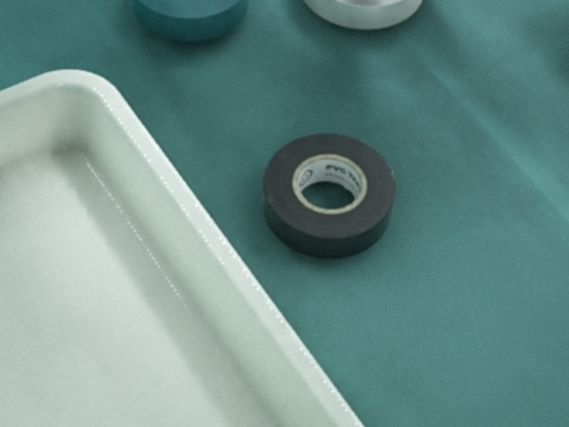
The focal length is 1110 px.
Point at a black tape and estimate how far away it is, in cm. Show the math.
Location: (331, 234)
Edge pixels: (262, 196), (395, 196)
Span in pixels = 395 - 262 = 133 px
True span: about 6.6 cm
Depth = focal length * true span / span in pixels = 1110 * 6.6 / 133 = 55.1 cm
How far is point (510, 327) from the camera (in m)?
0.538
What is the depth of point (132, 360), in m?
0.512
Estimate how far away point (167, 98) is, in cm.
61.5
